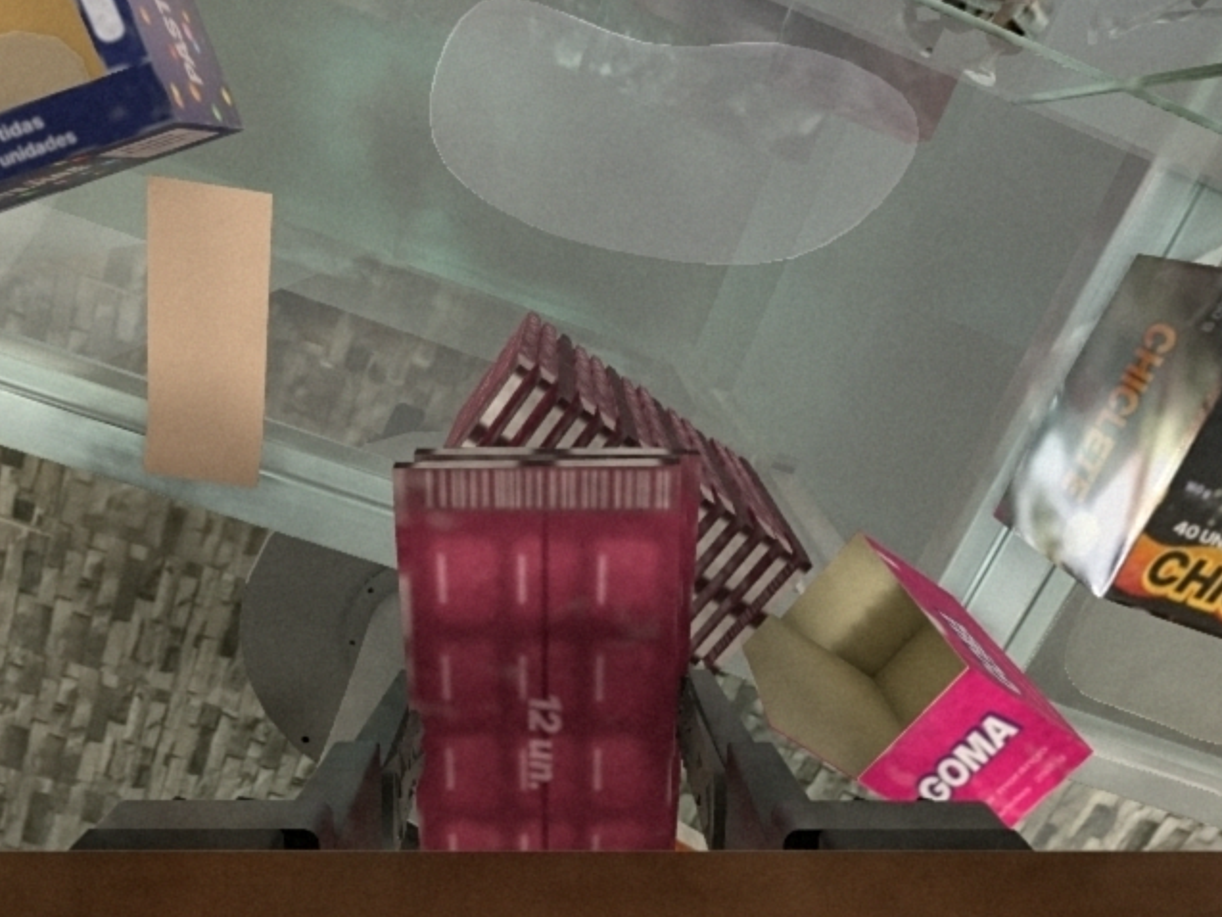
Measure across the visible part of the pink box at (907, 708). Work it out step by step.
True size ≈ 12.0 cm
Edge pixels: (800, 596), (1016, 822)
Size in the image = √((1016 − 800)² + (822 − 596)²) = 313 px
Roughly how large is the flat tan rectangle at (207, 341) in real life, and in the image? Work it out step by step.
True size ≈ 12.1 cm
Edge pixels: (206, 481), (210, 184)
Size in the image = √((210 − 206)² + (481 − 184)²) = 297 px
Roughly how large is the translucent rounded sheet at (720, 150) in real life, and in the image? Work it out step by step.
True size ≈ 17.9 cm
Edge pixels: (429, 101), (899, 181)
Size in the image = √((899 − 429)² + (181 − 101)²) = 477 px
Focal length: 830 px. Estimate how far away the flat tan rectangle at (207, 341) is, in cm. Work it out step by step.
Distance from the camera = focal length × true size ÷ size in the image = 830 × 12.1 ÷ 297 = 33.8 cm
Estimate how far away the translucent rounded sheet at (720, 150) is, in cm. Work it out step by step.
Distance from the camera = focal length × true size ÷ size in the image = 830 × 17.9 ÷ 477 = 31.1 cm
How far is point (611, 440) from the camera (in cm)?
25.7
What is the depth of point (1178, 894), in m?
0.08
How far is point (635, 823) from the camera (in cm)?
16.2
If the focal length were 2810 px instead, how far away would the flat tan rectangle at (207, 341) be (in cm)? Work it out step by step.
Distance from the camera = focal length × true size ÷ size in the image = 2810 × 12.1 ÷ 297 = 114.5 cm
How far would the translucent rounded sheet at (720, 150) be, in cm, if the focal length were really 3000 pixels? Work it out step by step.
Distance from the camera = focal length × true size ÷ size in the image = 3000 × 17.9 ÷ 477 = 112.6 cm
